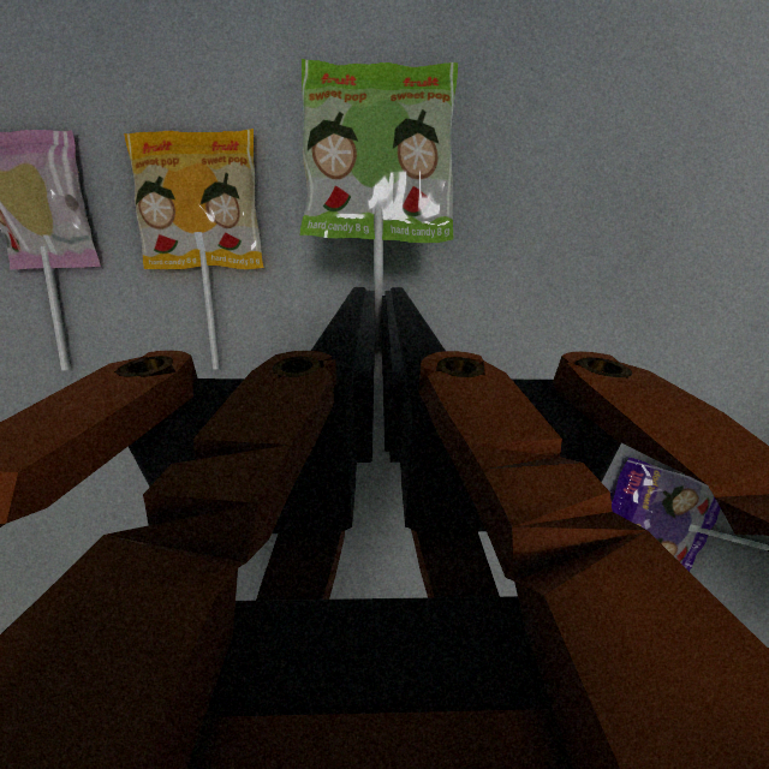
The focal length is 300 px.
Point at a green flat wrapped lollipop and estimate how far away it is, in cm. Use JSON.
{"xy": [389, 164], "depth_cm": 10.1}
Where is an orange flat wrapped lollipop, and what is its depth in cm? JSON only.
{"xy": [189, 186], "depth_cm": 13.7}
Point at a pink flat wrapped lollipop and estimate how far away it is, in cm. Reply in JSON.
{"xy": [51, 192], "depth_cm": 13.5}
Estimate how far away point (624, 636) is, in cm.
1.4
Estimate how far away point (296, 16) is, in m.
0.136
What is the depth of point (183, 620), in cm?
1.5
